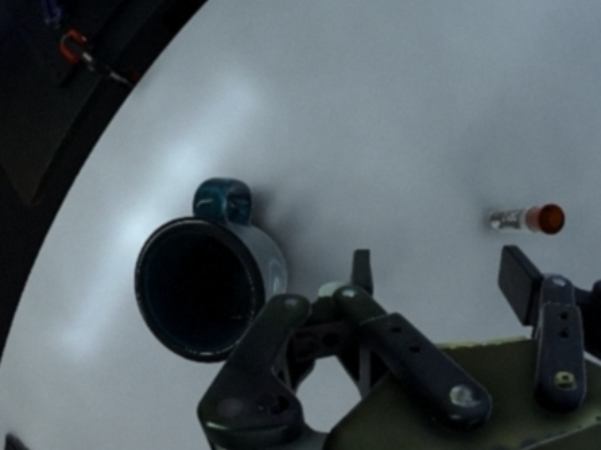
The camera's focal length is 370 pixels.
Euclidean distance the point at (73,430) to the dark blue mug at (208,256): 35.5 centimeters
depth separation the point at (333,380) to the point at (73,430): 6.8 centimeters
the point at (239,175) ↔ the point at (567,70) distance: 34.5 centimeters
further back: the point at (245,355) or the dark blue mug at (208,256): the dark blue mug at (208,256)
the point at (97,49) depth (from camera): 35.2 centimeters
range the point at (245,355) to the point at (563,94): 36.2 centimeters
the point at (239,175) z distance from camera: 33.6 centimeters
